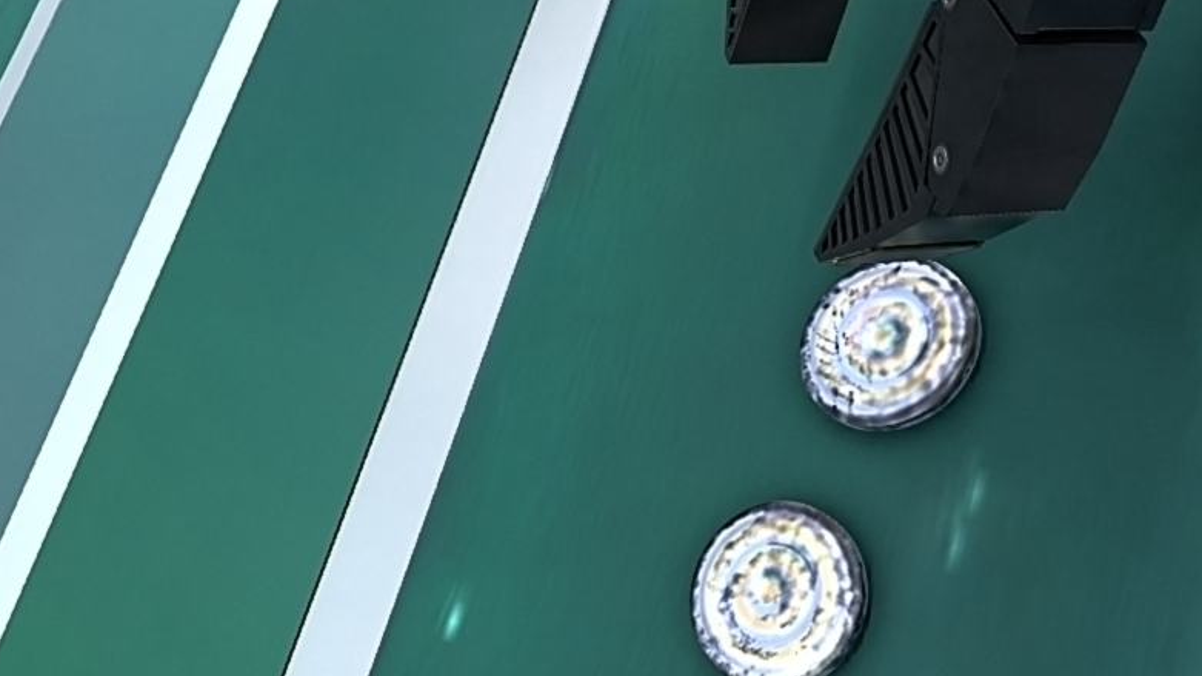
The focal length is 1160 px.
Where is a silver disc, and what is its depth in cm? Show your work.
Position in the image: (878, 313)
Edge pixels: (823, 410), (957, 277)
Size in pixels = sqrt((957 - 823)**2 + (410 - 277)**2) = 189 px
True size ~ 4.7 cm
Distance = focal length * true size / size in pixels = 1160 * 4.7 / 189 = 28.8 cm
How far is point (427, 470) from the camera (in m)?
0.388
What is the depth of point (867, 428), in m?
0.293
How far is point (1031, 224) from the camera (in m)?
0.292
